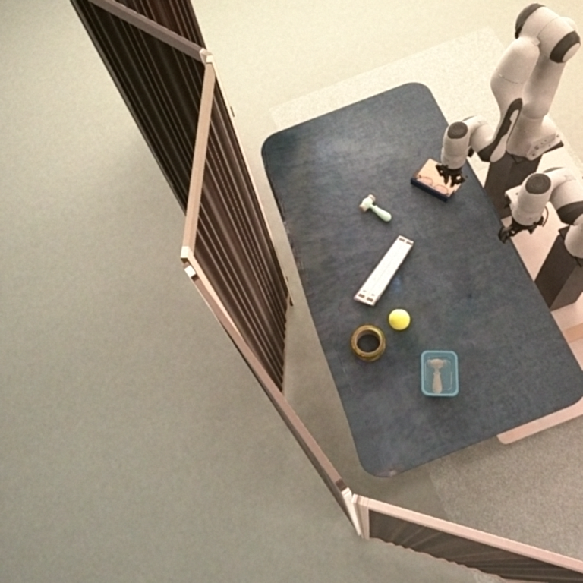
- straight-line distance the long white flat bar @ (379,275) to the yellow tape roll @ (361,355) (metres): 0.34
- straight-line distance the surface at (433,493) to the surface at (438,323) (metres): 0.92
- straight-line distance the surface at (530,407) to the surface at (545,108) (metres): 1.04
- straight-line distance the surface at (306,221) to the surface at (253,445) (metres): 1.13
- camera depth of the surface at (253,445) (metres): 3.10
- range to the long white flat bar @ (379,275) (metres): 2.51
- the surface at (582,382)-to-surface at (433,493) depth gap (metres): 0.64
